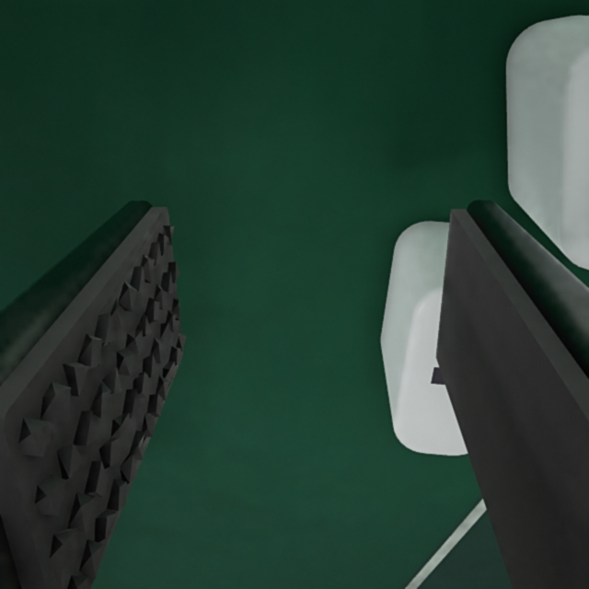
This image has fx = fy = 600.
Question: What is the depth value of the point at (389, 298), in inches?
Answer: 6.7 inches

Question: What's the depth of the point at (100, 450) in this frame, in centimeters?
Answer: 5.9 centimeters

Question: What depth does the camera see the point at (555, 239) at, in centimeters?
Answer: 12.7 centimeters

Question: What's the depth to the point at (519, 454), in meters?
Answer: 0.054 meters

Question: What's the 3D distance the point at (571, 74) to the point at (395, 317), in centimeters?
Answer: 7.1 centimeters

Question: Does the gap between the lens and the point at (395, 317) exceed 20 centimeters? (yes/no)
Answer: no

